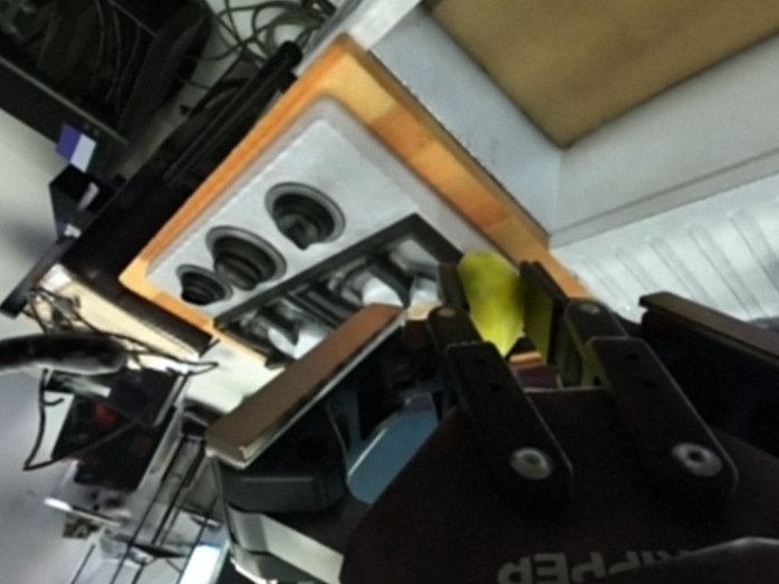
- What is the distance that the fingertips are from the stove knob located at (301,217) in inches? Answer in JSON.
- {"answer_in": 4.8}
